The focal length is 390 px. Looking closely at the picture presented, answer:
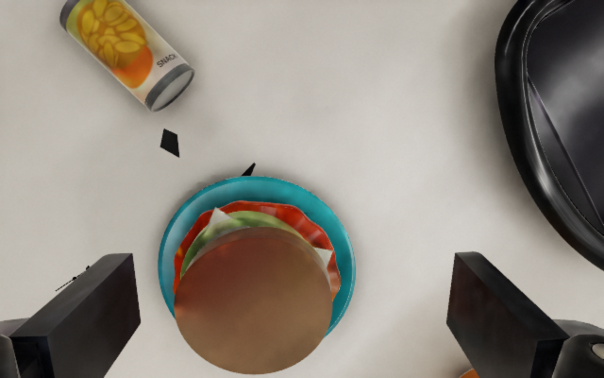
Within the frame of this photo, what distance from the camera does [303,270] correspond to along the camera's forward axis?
16.5 centimetres

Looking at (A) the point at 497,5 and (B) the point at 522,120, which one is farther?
(A) the point at 497,5

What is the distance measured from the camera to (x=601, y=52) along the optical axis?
204mm

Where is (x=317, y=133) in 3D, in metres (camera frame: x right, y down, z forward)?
(0.008, -0.029, 0.204)

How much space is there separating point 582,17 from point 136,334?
0.938 ft

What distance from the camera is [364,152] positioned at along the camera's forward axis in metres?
0.207

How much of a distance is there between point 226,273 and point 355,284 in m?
0.083

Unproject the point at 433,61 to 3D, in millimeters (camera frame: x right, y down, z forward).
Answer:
(67, -65, 202)

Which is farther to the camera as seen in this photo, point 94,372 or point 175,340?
point 175,340

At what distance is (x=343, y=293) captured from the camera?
20.9 cm

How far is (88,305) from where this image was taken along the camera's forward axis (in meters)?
0.082

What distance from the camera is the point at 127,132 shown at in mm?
198

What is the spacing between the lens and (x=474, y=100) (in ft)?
0.678

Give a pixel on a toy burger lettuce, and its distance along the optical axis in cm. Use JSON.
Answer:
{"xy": [247, 217], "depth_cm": 17.5}

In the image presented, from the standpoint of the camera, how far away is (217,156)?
0.664 ft

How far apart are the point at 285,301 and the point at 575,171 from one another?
0.488ft

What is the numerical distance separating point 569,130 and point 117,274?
0.735 feet

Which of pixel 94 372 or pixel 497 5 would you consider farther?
pixel 497 5
